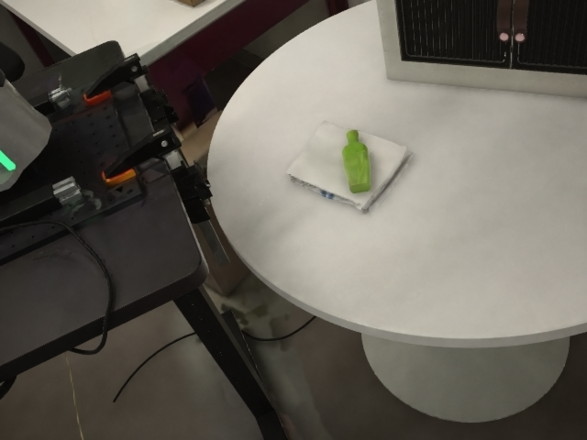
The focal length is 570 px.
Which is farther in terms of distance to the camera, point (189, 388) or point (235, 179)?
point (189, 388)

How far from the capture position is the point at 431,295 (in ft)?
2.539

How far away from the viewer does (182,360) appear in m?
1.687

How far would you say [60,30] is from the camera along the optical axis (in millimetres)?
1605

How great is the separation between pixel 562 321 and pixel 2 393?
65.1 centimetres

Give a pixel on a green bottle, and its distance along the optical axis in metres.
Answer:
(359,182), 0.894 metres

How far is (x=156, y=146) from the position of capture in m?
0.714

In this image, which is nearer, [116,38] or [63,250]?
[63,250]

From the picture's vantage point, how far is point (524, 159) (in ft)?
2.934

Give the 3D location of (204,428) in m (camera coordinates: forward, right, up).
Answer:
(1.530, -0.240, -0.560)

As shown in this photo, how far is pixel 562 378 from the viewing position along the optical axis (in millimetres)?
1396

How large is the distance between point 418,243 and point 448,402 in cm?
73.5

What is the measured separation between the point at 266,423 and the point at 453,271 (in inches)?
31.14

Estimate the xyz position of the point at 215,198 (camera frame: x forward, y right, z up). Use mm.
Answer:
(1004, -137, 38)

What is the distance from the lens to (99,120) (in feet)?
2.708

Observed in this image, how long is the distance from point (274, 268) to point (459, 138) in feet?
1.257

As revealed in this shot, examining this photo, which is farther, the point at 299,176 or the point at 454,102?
the point at 454,102

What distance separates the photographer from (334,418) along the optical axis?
1.464 metres
